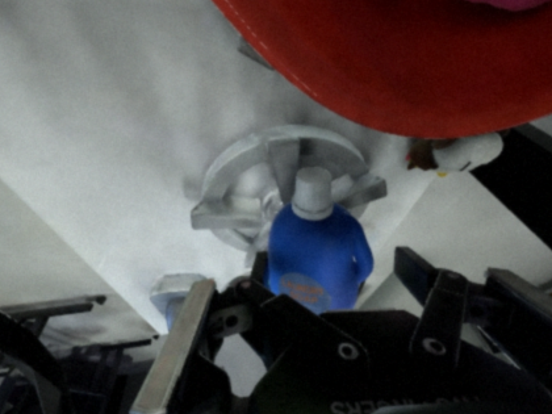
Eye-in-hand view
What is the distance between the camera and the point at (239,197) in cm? Estimated at 17.3 centimeters.
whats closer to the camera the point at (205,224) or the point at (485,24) Pretty sure it's the point at (485,24).
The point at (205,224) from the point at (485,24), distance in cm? 16.1 centimeters or so.
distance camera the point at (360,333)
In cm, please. Around 8.1 centimeters.
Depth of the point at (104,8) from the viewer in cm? Approximately 9.5 centimeters.
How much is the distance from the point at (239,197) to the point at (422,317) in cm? Estimated: 13.1 centimeters.
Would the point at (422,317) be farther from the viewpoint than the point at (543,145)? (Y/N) N
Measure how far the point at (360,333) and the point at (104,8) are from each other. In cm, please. The distance is about 15.8 centimeters.
